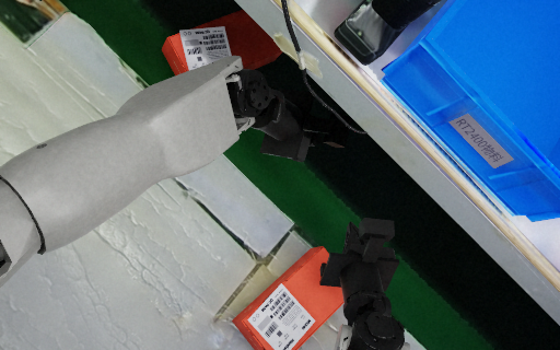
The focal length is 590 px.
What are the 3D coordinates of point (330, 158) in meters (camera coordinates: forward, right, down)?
(1.053, 0.090, -0.030)

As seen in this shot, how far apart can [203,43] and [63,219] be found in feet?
1.51

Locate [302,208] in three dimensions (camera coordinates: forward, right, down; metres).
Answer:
(1.012, 0.038, 0.057)

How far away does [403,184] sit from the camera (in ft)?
3.61

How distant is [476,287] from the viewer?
1113 mm

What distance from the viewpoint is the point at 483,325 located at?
43.36 inches

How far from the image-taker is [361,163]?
1.07 metres

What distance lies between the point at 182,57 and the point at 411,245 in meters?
0.52

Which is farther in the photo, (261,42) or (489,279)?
(489,279)

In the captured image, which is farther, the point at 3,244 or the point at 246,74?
the point at 246,74

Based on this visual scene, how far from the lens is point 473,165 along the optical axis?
2.044 feet

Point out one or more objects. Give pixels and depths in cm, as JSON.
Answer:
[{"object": "red box", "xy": [246, 335], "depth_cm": 89.9}, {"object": "white label", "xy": [280, 333], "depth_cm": 88.5}]

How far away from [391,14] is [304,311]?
1.625 feet

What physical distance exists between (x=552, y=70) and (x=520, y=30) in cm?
6.4

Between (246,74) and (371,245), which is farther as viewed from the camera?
(371,245)

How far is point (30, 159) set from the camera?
57.8 centimetres

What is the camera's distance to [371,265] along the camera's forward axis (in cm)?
84.1

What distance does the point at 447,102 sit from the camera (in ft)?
1.88
